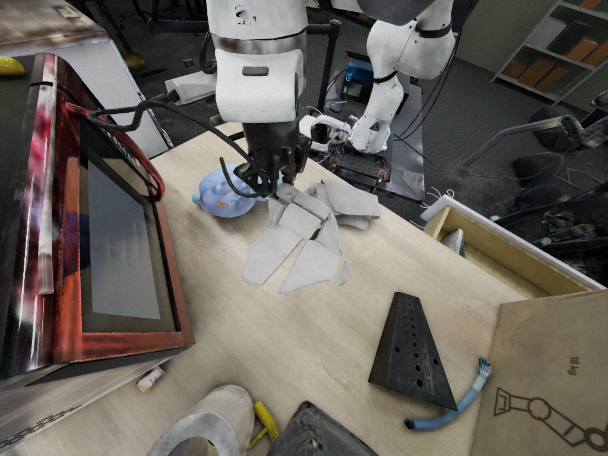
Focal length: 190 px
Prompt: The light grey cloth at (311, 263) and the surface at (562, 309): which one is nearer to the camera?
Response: The light grey cloth at (311, 263)

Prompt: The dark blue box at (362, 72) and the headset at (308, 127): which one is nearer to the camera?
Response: The headset

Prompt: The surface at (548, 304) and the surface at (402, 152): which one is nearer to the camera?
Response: The surface at (548, 304)

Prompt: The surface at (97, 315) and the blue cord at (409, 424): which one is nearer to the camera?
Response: The surface at (97, 315)

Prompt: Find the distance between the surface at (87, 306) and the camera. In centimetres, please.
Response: 18.3 cm

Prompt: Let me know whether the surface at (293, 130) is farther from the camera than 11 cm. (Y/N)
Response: Y

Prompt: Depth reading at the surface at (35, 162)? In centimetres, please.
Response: 20.3 cm

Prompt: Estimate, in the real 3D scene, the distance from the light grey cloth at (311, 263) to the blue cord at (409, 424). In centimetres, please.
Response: 35.6 cm

